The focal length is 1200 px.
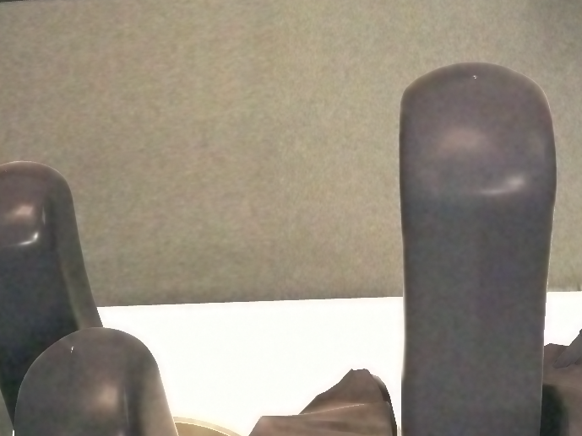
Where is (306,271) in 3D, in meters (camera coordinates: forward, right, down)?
(0.307, 0.004, 0.014)

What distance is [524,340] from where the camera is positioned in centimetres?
9.5

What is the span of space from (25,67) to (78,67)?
0.015m

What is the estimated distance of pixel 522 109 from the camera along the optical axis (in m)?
0.091

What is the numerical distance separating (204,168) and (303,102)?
0.032 meters

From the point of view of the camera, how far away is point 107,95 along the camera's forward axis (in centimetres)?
33.7

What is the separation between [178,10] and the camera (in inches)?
13.55

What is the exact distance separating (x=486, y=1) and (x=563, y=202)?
0.064 metres

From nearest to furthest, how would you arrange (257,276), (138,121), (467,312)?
(467,312)
(257,276)
(138,121)

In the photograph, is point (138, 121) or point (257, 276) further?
point (138, 121)

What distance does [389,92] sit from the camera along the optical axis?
1.061 feet

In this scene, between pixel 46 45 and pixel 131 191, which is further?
pixel 46 45

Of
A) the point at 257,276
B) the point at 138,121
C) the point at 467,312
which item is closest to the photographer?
the point at 467,312

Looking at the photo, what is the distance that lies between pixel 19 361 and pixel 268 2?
21.1cm

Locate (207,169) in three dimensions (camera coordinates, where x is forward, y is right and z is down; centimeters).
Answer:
(32.3, -2.2, -1.3)

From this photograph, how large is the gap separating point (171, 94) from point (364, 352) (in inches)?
3.74

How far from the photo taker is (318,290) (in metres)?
0.304

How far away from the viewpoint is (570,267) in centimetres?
29.5

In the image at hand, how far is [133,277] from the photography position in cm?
31.4

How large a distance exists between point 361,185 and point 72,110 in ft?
0.276

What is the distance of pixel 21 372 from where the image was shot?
147mm

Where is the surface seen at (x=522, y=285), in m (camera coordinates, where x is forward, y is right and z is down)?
(0.092, 0.018, 0.005)

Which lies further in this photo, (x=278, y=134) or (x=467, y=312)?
(x=278, y=134)
